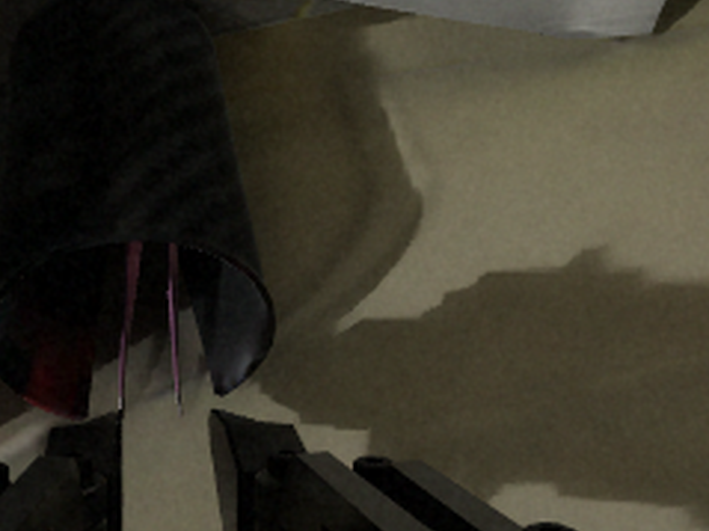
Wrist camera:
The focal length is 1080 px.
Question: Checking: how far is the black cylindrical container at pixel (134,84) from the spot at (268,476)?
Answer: 13.1 cm.

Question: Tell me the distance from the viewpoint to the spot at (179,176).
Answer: 24.5 cm.

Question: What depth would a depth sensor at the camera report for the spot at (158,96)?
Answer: 26.4 cm.

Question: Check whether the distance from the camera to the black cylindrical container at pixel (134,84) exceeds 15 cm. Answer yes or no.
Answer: Yes.

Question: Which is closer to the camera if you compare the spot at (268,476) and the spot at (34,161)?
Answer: The spot at (268,476).

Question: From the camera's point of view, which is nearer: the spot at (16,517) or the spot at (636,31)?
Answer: The spot at (16,517).

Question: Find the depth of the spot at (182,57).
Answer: 28.4 cm.

